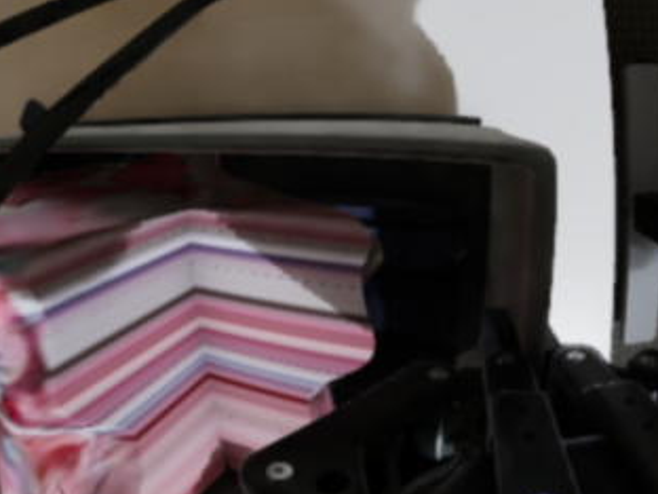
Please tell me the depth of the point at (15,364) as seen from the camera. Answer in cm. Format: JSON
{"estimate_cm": 11.4}
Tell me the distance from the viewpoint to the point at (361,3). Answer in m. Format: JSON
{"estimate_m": 0.258}
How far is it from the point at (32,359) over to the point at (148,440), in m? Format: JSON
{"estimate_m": 0.055}
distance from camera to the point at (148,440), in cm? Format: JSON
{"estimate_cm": 15.5}
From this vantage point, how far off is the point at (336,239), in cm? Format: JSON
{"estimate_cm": 14.7}
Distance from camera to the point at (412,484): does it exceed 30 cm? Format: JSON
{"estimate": false}
